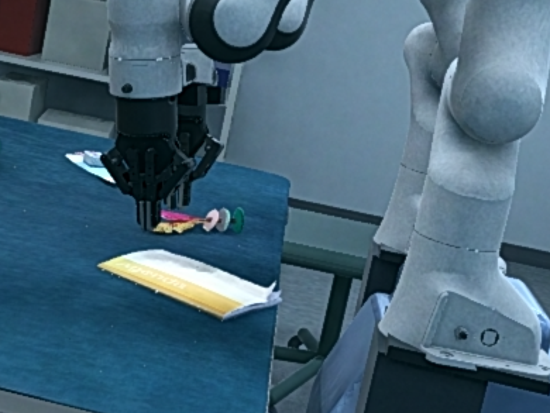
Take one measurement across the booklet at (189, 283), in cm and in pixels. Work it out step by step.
Real span ~ 22.5 cm
Opposite edges: (110, 259), (265, 307)
Span in the image = sqrt((265 - 110)**2 + (307 - 259)**2) = 162 px
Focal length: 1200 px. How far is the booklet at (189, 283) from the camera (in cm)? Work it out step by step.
Depth = focal length * real span / span in the image = 1200 * 22.5 / 162 = 166.7 cm
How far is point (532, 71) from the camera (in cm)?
142.2
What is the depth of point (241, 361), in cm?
139.4
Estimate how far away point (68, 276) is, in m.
1.584
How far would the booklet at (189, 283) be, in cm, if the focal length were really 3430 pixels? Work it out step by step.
Depth = focal length * real span / span in the image = 3430 * 22.5 / 162 = 476.4 cm
